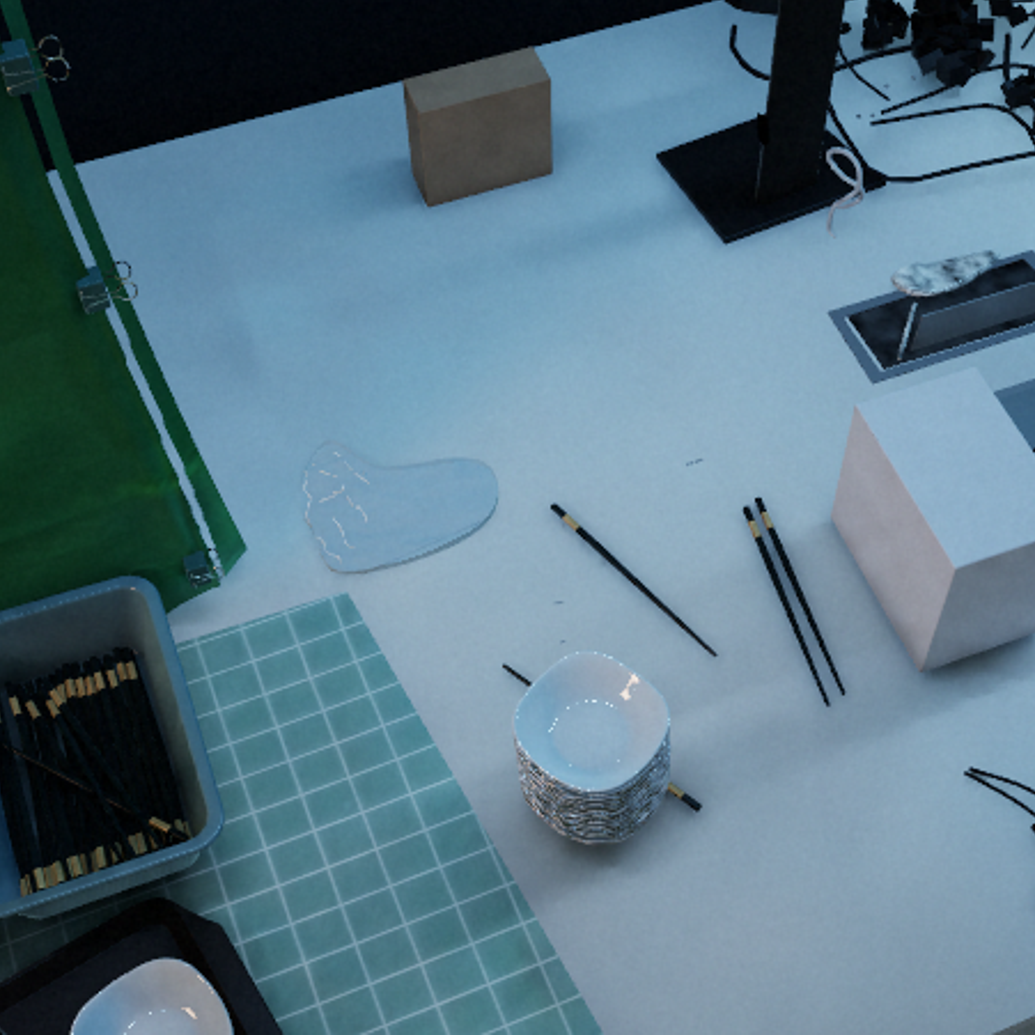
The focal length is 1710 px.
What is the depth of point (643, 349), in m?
1.916
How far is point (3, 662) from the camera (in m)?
1.645
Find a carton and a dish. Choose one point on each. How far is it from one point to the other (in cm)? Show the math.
Carton: at (976, 519), depth ≈ 154.9 cm
Dish: at (618, 717), depth ≈ 153.3 cm
Gap across the image ≈ 36.9 cm
Depth gap = 154.9 - 153.3 = 1.6 cm
Distance = √(gap across the image² + depth gap²) = √(36.9² + 1.6²) = 36.9 cm
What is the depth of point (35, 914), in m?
1.512
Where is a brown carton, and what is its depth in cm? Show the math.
Location: (483, 150)
Edges: (408, 145), (550, 109)
Span in the image = √((550 - 408)² + (145 - 109)²) = 146 px
Actual span ≈ 17.1 cm
Distance = focal length × actual span / span in the image = 1710 × 17.1 / 146 = 200.3 cm
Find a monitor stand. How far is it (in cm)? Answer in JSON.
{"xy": [735, 166], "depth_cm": 206.6}
